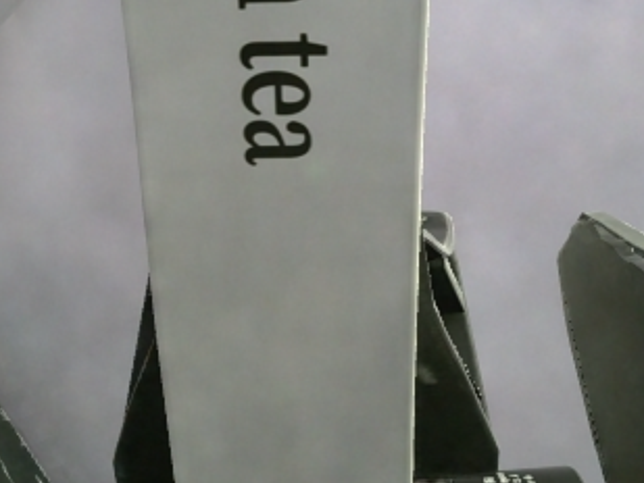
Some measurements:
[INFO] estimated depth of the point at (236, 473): 191 mm
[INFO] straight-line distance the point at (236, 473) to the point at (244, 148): 65 mm
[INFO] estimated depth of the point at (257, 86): 149 mm
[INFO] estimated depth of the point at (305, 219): 162 mm
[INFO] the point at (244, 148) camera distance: 155 mm
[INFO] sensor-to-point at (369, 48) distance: 146 mm
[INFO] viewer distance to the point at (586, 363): 146 mm
